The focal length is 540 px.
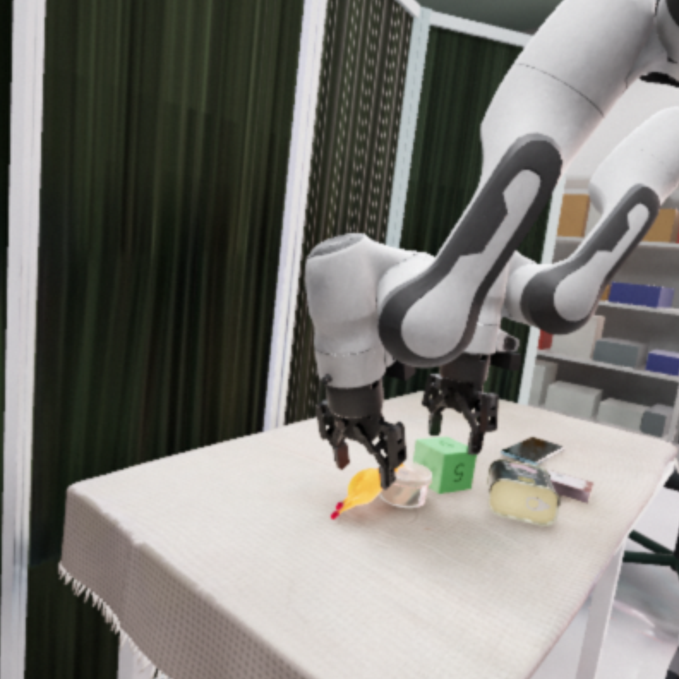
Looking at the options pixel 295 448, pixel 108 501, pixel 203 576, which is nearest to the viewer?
pixel 203 576

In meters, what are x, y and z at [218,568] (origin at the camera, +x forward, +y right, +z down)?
(0.608, -0.138, 0.260)

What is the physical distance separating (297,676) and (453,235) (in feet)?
1.43

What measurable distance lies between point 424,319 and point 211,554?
0.37 meters

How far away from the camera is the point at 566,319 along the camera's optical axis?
775 millimetres

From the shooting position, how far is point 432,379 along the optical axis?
943 mm

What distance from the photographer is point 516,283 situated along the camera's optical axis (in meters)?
0.84

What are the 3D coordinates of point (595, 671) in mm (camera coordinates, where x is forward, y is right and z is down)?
(1371, 627, 815)

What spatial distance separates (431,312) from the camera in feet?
1.80

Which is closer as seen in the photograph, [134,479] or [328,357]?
[328,357]

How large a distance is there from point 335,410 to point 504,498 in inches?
12.44

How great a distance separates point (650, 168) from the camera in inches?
32.85

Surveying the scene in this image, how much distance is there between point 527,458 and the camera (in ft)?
3.55

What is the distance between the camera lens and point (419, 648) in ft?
1.73

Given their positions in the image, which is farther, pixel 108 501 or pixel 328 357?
pixel 108 501

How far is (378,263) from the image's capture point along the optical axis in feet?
2.10

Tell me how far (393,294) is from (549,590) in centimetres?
40.4
